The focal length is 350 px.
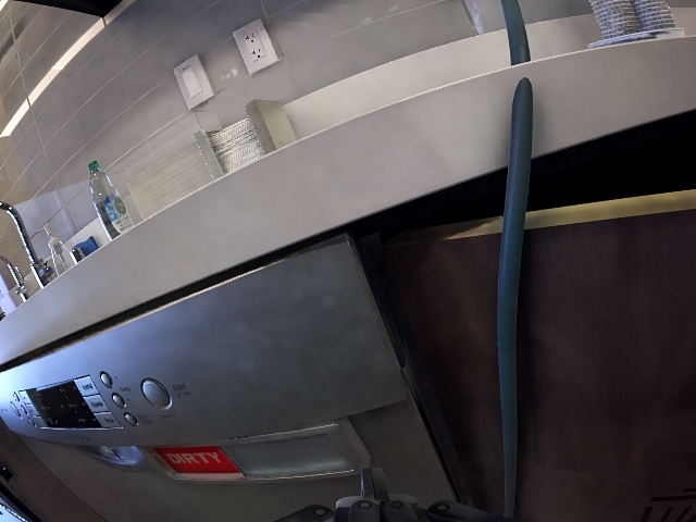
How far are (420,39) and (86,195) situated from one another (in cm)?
96.6

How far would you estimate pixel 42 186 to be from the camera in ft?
2.623

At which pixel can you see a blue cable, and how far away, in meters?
[513, 249], 0.124 meters

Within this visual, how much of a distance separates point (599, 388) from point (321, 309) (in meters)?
0.146

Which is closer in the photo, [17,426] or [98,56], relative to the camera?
[17,426]

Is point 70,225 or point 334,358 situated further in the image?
point 70,225

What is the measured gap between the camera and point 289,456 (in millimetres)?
189

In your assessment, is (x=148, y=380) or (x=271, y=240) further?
(x=148, y=380)

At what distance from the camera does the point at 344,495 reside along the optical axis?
224 millimetres

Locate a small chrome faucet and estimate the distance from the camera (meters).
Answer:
(25, 290), 0.877 meters

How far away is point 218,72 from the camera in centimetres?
65.9

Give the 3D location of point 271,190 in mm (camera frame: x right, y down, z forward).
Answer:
(-31, -29, 138)

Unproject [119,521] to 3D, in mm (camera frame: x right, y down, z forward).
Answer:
(-369, 420, 360)

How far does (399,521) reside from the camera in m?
0.105

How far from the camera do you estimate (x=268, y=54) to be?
2.084ft

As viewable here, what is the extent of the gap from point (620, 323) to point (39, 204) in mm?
1364

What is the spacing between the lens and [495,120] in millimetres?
118

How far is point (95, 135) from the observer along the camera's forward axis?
0.729 m

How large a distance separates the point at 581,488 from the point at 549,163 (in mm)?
225
